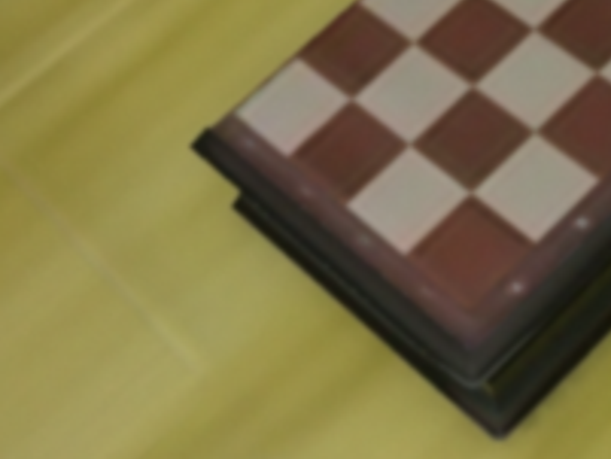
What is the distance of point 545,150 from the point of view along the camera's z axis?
0.391 metres

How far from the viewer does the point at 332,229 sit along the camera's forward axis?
1.302 ft

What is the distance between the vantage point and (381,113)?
413mm

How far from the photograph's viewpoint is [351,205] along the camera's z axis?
39.9cm

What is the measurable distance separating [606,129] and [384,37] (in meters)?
0.078

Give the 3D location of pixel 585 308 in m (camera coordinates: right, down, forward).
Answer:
(0.081, 0.023, 0.395)

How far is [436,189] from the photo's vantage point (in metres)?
0.394

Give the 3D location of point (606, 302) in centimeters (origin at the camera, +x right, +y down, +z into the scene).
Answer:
(8.8, 2.1, 39.8)

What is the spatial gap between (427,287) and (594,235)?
0.048m

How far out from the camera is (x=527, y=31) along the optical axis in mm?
413

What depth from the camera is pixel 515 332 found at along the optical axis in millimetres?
364

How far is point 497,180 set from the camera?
0.390m

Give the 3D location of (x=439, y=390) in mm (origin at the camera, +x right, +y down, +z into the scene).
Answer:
(39, 47, 403)

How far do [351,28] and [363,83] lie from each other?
22 millimetres

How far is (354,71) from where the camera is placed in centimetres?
42.3

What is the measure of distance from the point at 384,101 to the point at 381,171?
0.081 feet

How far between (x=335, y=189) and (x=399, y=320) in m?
0.048

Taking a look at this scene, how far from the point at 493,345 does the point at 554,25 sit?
10.7 cm
